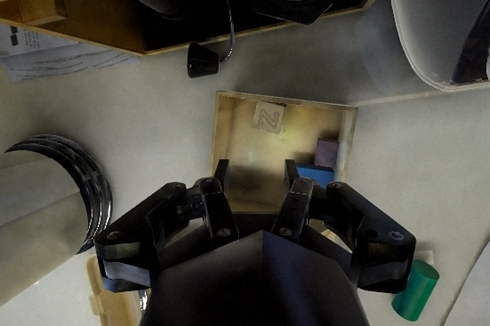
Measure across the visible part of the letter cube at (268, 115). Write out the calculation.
Real span ≈ 3.1 cm
Edge pixels: (254, 112), (283, 120)
Apparent span = √((283 − 254)² + (120 − 112)²) = 30 px
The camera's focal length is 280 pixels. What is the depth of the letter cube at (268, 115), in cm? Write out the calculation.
Depth = focal length × real span ÷ apparent span = 280 × 3.1 ÷ 30 = 28.9 cm
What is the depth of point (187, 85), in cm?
32.9
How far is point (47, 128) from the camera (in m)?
0.364
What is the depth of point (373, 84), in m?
0.300
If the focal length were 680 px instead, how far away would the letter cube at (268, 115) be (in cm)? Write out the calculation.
Depth = focal length × real span ÷ apparent span = 680 × 3.1 ÷ 30 = 70.3 cm
